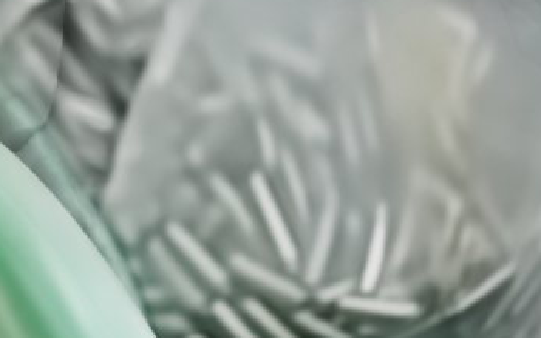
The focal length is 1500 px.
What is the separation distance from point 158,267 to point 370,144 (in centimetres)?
5.6

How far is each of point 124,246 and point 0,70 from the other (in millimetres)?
49

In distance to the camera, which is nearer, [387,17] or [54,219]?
[54,219]

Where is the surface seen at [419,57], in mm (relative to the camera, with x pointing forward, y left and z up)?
(359, -36, 27)

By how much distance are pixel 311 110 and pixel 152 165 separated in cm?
3.9

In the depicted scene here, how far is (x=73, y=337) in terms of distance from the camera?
282 millimetres

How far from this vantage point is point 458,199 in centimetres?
35.2

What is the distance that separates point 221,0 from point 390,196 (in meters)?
0.06

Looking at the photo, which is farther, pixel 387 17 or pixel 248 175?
pixel 387 17

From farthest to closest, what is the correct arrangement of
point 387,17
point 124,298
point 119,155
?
point 387,17 > point 119,155 > point 124,298

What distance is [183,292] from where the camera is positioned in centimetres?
33.2

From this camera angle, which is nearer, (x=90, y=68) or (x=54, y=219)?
(x=54, y=219)

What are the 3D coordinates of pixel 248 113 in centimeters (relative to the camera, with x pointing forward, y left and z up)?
(33.4, 0.5, 1.2)

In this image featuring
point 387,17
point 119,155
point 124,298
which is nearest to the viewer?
point 124,298

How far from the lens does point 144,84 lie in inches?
13.04

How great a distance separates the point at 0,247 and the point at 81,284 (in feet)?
0.06

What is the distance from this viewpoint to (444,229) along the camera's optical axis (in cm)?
34.7

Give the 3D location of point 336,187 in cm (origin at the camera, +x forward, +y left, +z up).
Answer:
(33.6, -1.5, -0.4)

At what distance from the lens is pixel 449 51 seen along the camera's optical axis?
1.194 feet

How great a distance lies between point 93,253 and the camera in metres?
0.29

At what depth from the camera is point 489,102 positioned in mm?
364

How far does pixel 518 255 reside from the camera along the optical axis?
14.23 inches

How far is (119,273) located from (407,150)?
2.87 inches
